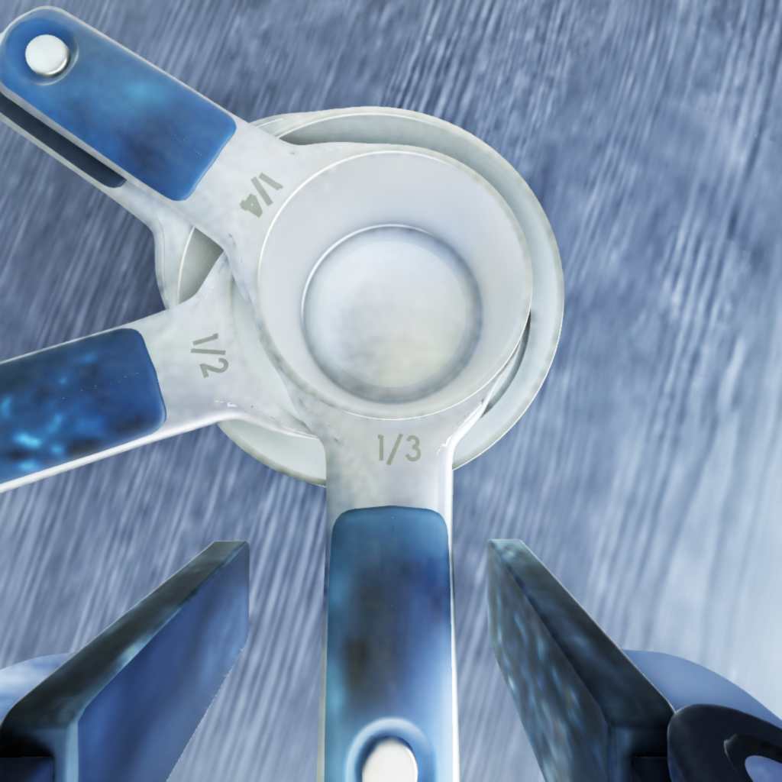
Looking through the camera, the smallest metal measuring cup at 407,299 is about 89 millimeters away.
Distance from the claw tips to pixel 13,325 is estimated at 163 millimeters.
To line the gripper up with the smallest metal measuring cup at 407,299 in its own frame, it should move 10 millimeters right and 70 millimeters up.
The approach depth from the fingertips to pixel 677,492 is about 38 millimeters.
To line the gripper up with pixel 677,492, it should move 106 millimeters right and 8 millimeters up.
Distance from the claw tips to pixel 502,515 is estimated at 59 millimeters.
